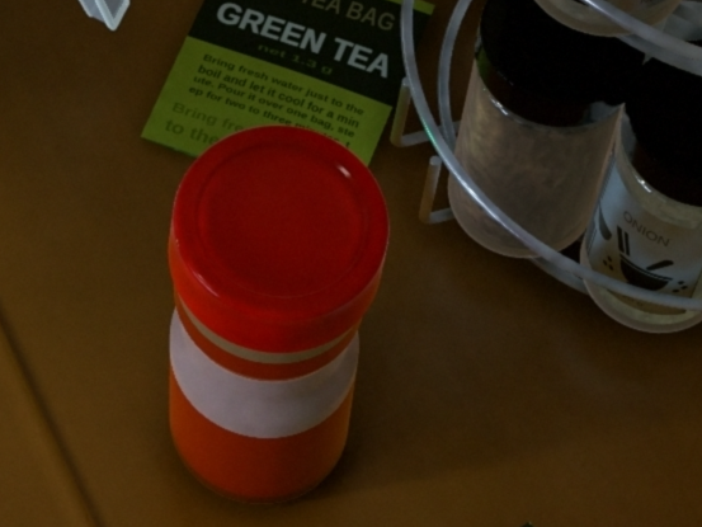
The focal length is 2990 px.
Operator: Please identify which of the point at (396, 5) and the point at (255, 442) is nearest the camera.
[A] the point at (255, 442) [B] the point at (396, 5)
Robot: A
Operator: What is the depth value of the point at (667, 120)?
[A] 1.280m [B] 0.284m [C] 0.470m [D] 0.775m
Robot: D
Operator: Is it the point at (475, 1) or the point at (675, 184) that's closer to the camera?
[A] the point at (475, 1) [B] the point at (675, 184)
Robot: B
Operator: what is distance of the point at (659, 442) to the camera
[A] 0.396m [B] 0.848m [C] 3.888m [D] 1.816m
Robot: B
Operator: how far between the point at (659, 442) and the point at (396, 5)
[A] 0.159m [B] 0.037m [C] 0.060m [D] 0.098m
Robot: A
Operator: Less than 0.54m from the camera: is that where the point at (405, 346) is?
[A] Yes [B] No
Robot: B
